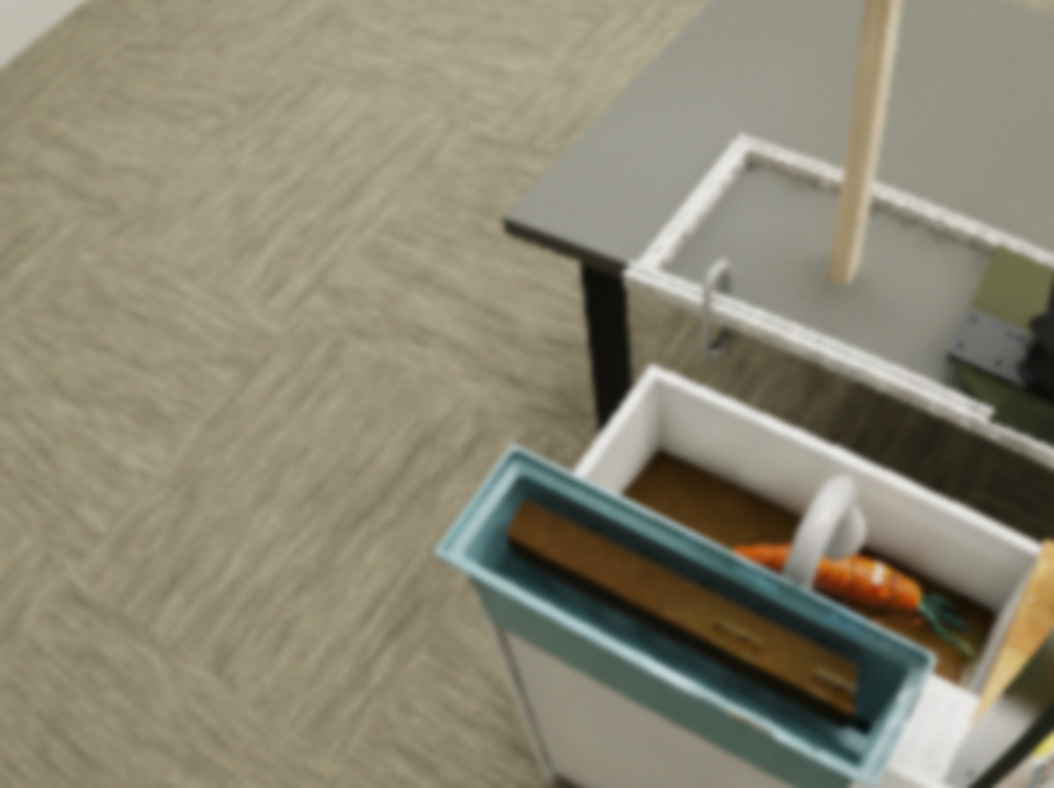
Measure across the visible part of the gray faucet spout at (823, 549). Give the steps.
Physical size ≈ 7.0 cm
Endpoints: (804, 588), (854, 488)
Size in pixels = √((854 - 804)² + (588 - 488)²) = 112 px
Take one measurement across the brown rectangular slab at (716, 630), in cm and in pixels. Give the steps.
Physical size ≈ 25.4 cm
Endpoints: (507, 526), (854, 699)
Size in pixels = √((854 - 507)² + (699 - 526)²) = 388 px
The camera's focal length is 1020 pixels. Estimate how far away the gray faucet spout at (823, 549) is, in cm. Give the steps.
Depth = focal length × physical size / size in pixels = 1020 × 7.0 / 112 = 63.8 cm
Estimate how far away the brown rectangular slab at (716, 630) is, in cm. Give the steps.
Depth = focal length × physical size / size in pixels = 1020 × 25.4 / 388 = 66.8 cm
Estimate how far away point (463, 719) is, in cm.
137.3
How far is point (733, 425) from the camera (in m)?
0.933
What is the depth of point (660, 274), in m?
0.997
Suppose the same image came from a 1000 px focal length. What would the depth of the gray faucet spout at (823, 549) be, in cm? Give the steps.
Depth = focal length × physical size / size in pixels = 1000 × 7.0 / 112 = 62.5 cm
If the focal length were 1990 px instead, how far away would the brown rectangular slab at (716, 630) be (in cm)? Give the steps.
Depth = focal length × physical size / size in pixels = 1990 × 25.4 / 388 = 130.3 cm
